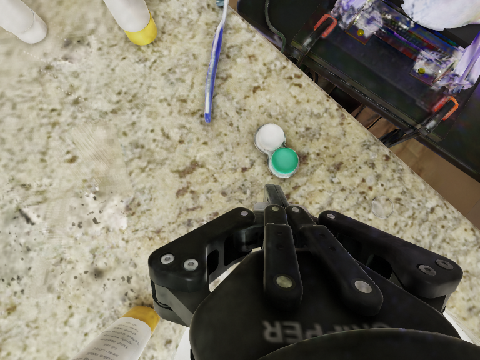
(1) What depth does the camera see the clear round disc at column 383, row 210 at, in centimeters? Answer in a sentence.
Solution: The estimated depth of the clear round disc at column 383, row 210 from the camera is 25.2 cm.
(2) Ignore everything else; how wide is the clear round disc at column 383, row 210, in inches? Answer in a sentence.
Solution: Edge to edge, the clear round disc at column 383, row 210 spans 1.1 in.
